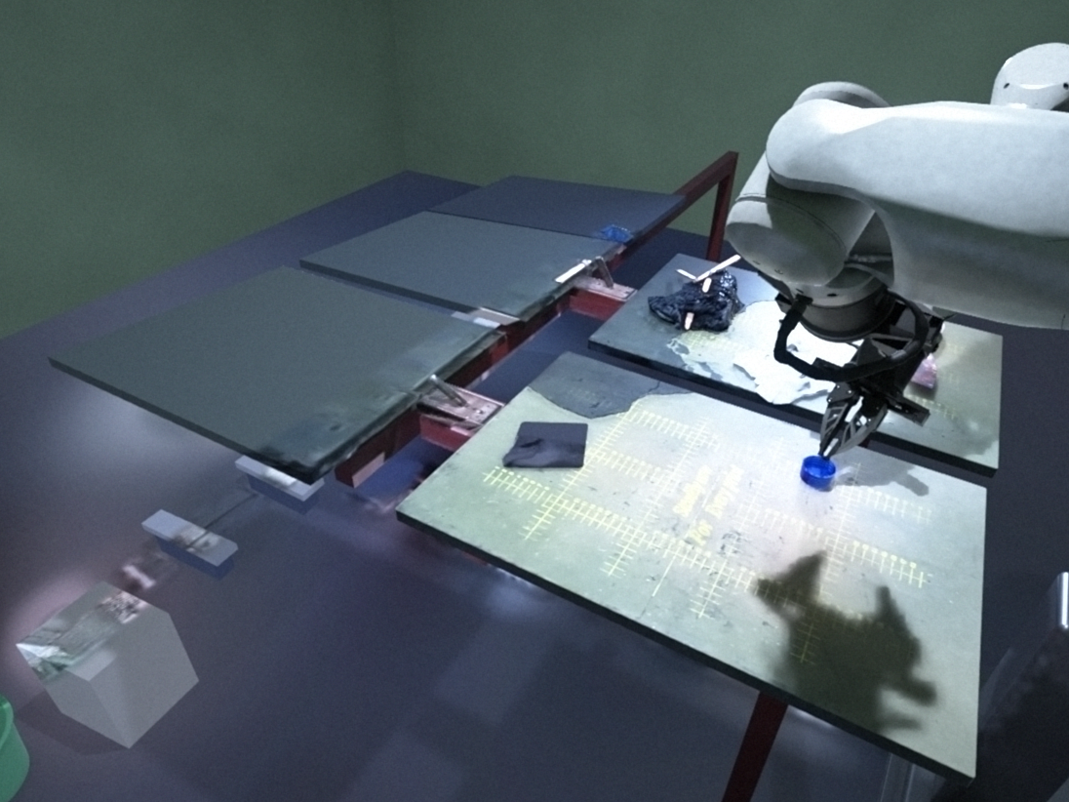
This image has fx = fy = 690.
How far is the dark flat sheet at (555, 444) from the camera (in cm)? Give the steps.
Physical size ≈ 9.4 cm
Endpoints: (513, 444), (586, 444)
Size in pixels = 586 − 513 = 73 px
Depth = focal length × physical size ÷ size in pixels = 690 × 9.4 ÷ 73 = 88.8 cm
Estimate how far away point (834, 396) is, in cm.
84.3
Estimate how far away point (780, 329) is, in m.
0.485
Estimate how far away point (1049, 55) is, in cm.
88.1
